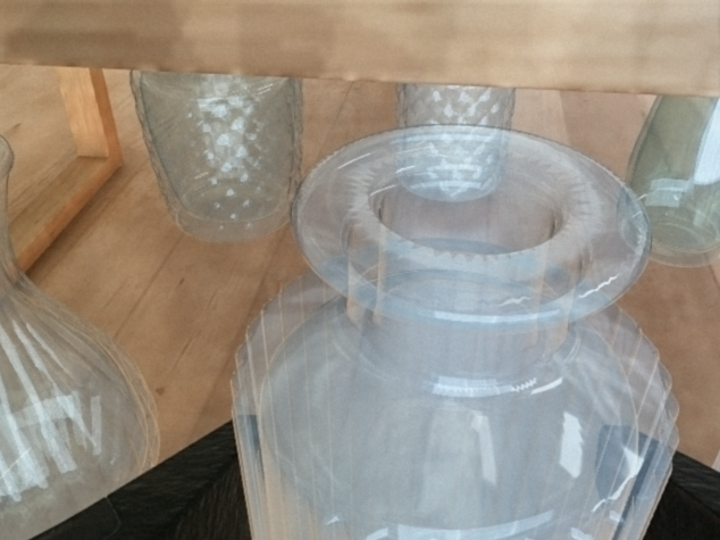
(1) Give me the difference in range between the spot at column 94, row 182 and the spot at column 254, row 300, the first being farther. I need it in centimetres. No need to be exact. Return JSON.
Solution: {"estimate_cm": 7}
(2) how far away is the spot at column 254, row 300 from the clear vase at column 438, row 307
I need it in centimetres. No need to be exact. Return JSON.
Solution: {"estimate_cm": 23}
(3) How far does the clear vase at column 438, row 307 lie from the point of view of this shot? I need it in centimetres. No need to be exact. Return JSON.
Solution: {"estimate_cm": 6}
(4) Depth to the spot at column 526, row 1, please. I need it in centimetres. No need to be exact. Return JSON.
Solution: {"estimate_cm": 7}
(5) Find the depth of the spot at column 254, row 3. I need it in centimetres. No need to be exact. Return JSON.
Solution: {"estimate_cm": 7}
